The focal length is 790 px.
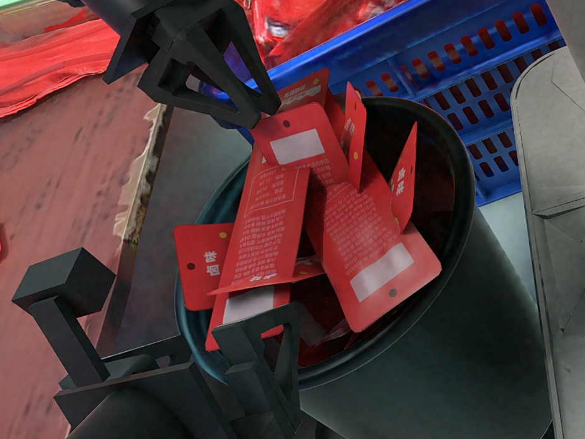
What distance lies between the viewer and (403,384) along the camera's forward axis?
55.0 cm

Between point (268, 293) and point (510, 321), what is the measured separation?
20.4cm

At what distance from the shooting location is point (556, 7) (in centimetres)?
32.8

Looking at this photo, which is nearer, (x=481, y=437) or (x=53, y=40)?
(x=481, y=437)

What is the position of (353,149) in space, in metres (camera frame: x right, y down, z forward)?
(0.042, -0.048, 0.542)

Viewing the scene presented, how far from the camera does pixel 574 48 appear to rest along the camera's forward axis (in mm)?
344

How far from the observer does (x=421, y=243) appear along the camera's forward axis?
1.613 ft

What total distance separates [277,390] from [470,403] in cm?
24.2

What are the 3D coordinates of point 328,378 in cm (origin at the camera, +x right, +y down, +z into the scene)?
(2.3, 10.0, 50.3)

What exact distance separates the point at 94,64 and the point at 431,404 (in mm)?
565

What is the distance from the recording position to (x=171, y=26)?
20.60 inches

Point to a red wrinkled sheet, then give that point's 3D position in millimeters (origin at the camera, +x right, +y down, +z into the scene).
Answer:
[10,56], at (-347, -201, 982)

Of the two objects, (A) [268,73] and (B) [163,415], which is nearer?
(B) [163,415]

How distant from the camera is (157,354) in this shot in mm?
501

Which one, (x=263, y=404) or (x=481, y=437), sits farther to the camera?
(x=481, y=437)

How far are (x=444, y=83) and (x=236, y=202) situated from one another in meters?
0.332

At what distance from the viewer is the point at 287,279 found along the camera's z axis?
0.503 m

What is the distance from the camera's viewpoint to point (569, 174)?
667 mm
